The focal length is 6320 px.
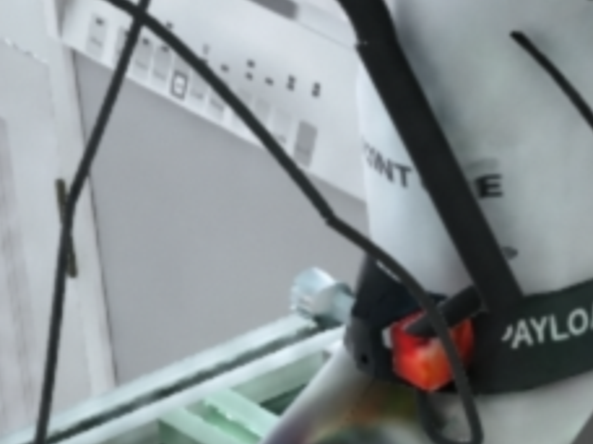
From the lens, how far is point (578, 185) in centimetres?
242.0

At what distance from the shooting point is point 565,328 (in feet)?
7.993

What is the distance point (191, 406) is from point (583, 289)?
1.003 feet

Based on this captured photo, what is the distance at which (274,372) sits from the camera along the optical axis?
2715mm

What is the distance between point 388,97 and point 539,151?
66 millimetres

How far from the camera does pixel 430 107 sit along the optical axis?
238.7cm

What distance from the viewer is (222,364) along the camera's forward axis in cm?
272.8

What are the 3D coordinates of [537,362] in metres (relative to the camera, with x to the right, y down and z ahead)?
(0.093, 0.054, 2.437)

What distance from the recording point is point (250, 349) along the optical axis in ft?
8.973

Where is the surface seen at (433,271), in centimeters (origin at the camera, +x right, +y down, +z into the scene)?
(5.3, 1.9, 243.8)

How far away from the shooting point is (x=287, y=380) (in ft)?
8.924

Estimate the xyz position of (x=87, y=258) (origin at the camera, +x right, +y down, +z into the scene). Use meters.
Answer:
(-0.119, 0.021, 3.586)

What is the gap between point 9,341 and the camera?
12.238 feet

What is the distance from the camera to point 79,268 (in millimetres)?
3598
